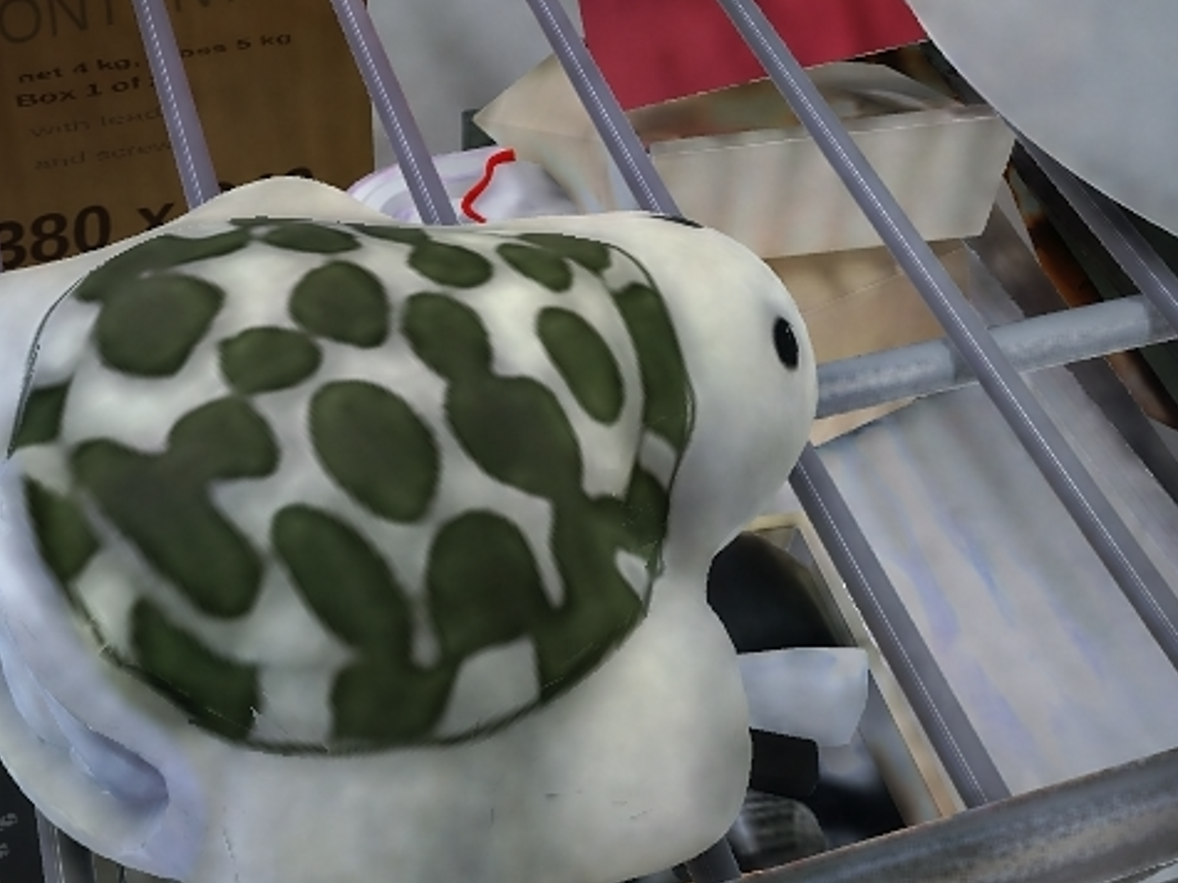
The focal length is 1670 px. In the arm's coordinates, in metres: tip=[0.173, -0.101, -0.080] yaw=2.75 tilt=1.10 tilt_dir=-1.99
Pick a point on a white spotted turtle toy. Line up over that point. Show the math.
White spotted turtle toy: pixel (169, 467)
Going straight down, the gripper lands at: (434, 840)
Error right in the picture ~ -0.016 m
Error up in the picture ~ 0.020 m
Picture right, in the arm's axes = (cos(yaw), sin(yaw)) = (cos(2.75), sin(2.75)) = (-0.924, 0.382)
Picture up, in the arm's axes = (-sin(yaw), cos(yaw)) = (-0.382, -0.924)
Move = error right * picture right + error up * picture up = -0.016 * (-0.924, 0.382) + 0.020 * (-0.382, -0.924) = (0.007, -0.025) m
Goal = tip + move = (0.173, -0.101) + (0.007, -0.025) = (0.180, -0.126) m
Length of the move = sqrt(0.007**2 + (-0.025)**2) = 0.026 m
Lined up before moving (within 0.02 m)? 0.026 >= 0.02, so no
